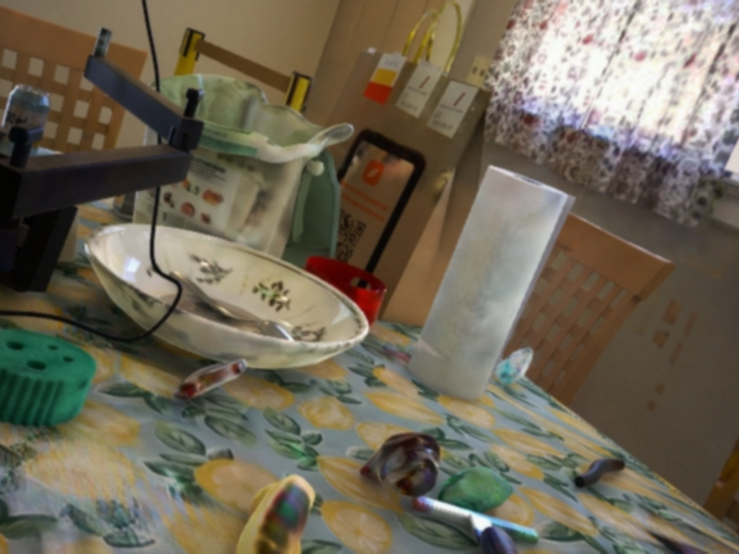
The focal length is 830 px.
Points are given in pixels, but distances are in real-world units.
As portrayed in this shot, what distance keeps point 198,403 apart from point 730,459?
0.84 metres

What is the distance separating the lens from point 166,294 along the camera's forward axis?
0.99m

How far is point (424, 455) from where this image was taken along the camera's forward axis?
0.69 metres

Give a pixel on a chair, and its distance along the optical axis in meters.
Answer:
[638,271], 1.643 meters

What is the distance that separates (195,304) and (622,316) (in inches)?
36.72

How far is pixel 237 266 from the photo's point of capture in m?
1.08

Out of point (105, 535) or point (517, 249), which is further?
point (517, 249)

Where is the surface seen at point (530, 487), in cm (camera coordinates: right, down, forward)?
(16.6, 21.9, 86.4)

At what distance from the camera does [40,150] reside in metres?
1.50

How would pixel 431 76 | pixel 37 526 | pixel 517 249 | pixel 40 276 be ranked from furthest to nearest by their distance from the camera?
pixel 431 76 > pixel 517 249 > pixel 40 276 > pixel 37 526

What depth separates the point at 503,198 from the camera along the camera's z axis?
0.99m

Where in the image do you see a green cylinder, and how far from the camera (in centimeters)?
(8, 359), 63.0 centimeters

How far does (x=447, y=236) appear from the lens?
127.9cm

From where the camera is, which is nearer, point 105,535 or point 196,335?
point 105,535

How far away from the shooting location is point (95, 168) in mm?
505

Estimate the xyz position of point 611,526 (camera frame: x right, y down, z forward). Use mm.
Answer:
(244, 252, 847)

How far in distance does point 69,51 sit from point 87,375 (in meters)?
1.46

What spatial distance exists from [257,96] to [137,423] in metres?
0.68

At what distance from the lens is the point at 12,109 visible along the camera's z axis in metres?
1.33
